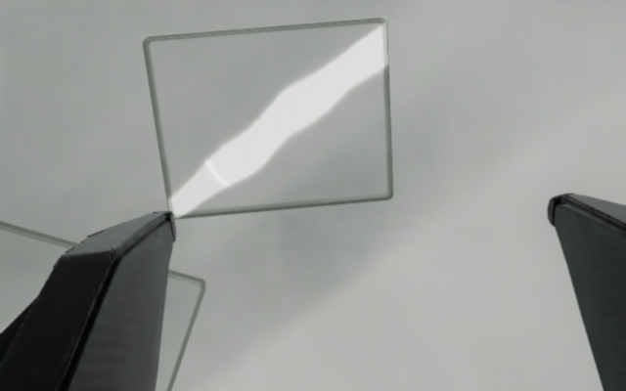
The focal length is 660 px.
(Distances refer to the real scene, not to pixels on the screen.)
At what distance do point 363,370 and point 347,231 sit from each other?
38 mm

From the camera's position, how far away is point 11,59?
136mm

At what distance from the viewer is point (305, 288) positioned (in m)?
0.16

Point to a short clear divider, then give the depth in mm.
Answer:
(231, 130), 142 mm

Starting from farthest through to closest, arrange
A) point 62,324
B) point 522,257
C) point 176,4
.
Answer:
point 522,257 → point 176,4 → point 62,324

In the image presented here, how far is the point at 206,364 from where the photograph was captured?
6.41 inches

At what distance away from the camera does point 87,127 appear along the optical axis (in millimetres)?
142

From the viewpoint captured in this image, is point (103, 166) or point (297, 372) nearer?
point (103, 166)

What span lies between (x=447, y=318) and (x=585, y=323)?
0.216ft

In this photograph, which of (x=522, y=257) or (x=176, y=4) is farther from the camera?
(x=522, y=257)

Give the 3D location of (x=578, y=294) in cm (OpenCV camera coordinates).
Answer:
(4.1, 1.5, 10.1)

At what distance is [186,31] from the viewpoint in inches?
5.38

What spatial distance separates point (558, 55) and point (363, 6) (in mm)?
44

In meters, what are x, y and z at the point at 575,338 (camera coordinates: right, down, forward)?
(0.067, 0.036, 0.167)

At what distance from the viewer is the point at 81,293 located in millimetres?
74

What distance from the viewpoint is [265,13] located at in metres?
0.14

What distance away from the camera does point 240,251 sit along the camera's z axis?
0.15 meters

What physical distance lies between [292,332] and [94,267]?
3.51 inches
